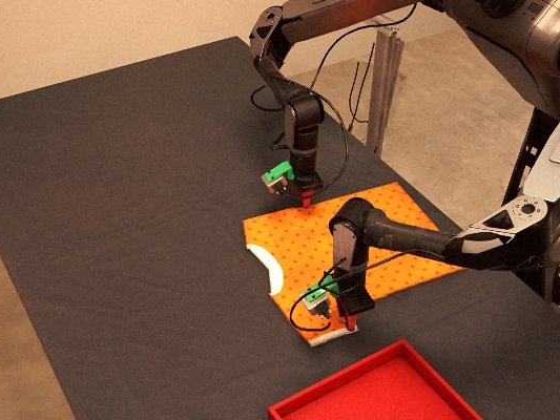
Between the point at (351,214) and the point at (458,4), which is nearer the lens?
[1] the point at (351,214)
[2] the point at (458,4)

1

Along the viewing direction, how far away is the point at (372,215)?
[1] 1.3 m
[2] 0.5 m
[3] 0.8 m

1

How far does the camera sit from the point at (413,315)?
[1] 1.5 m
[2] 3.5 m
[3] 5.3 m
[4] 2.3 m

1

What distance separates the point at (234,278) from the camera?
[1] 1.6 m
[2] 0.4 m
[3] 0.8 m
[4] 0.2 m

1

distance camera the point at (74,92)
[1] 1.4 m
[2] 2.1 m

2

